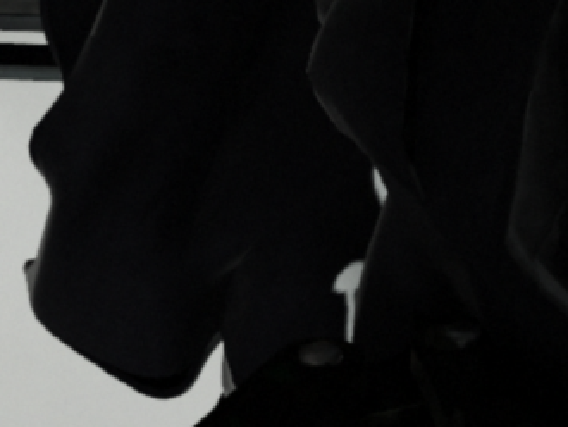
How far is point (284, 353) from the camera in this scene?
0.117m

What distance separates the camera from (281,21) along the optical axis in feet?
0.607

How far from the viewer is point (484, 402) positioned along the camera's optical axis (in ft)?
0.319

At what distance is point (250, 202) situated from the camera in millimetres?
180

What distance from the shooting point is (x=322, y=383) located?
11.0cm

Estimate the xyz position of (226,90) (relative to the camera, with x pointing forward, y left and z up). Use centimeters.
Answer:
(19.0, 1.1, 2.4)

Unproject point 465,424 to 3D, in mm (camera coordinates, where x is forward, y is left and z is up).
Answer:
(94, -18, -21)

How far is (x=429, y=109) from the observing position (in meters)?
0.110

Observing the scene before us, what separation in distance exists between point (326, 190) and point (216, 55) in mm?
33

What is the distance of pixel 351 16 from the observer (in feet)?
0.367

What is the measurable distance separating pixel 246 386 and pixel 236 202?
0.248 ft

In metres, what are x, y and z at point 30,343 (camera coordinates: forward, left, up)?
(0.573, 0.149, -0.077)

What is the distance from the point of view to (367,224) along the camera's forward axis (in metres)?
0.172

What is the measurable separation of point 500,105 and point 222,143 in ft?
0.313

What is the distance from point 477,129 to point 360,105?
0.014 m

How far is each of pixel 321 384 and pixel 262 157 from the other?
7.8cm

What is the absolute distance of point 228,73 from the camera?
186mm

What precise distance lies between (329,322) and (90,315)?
5.2 cm
